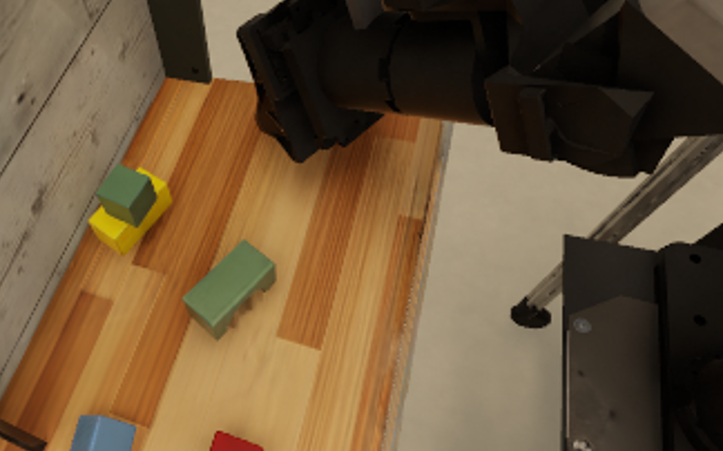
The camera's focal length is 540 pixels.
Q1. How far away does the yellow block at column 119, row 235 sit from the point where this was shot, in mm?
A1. 353 mm

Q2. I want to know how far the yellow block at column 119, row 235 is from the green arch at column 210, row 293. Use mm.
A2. 83 mm

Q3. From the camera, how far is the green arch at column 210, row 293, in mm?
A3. 341 mm

